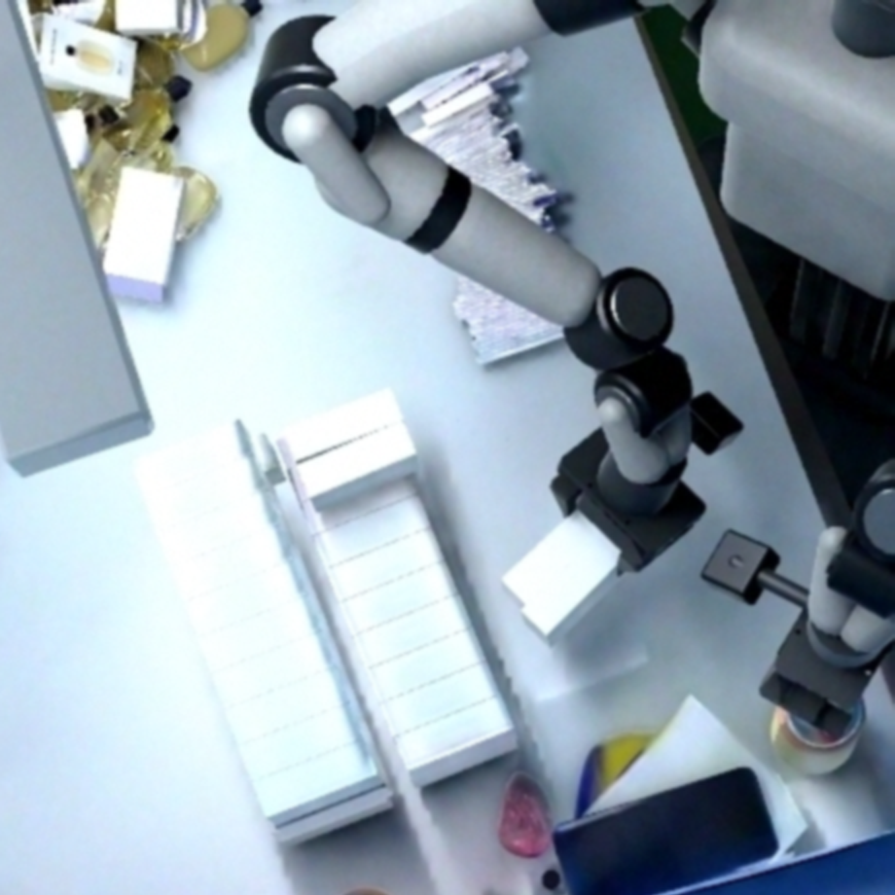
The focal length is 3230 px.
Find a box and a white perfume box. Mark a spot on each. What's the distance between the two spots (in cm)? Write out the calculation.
Box: pixel (527, 579), depth ≈ 248.2 cm
White perfume box: pixel (126, 252), depth ≈ 266.5 cm
Difference across the image ≈ 41.9 cm
Depth difference = 266.5 − 248.2 = 18.3 cm
Straight-line distance = √(difference across the image² + depth difference²) = √(41.9² + 18.3²) = 45.7 cm
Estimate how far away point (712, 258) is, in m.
2.676
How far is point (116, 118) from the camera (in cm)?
269.3
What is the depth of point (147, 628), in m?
2.638
